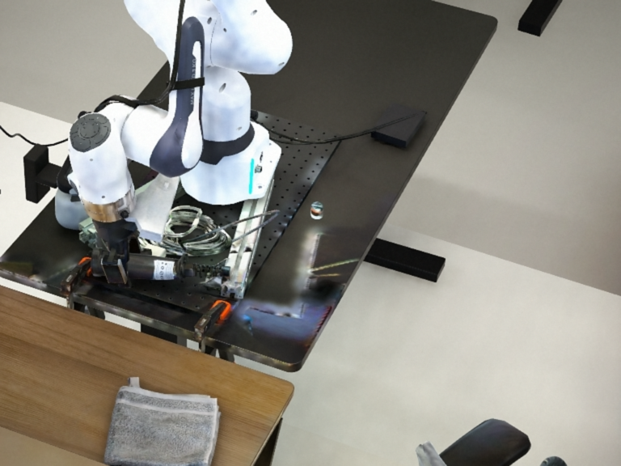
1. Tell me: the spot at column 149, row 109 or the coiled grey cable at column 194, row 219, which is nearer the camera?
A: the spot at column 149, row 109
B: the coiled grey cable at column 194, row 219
A
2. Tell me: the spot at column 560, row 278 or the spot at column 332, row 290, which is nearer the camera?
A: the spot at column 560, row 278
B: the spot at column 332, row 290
B
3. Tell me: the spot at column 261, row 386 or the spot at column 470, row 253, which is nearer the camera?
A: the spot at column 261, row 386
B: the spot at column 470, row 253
A
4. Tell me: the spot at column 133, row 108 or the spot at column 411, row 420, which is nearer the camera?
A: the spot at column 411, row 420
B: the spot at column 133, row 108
B
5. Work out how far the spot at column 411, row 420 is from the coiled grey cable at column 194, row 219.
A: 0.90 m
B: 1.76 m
A
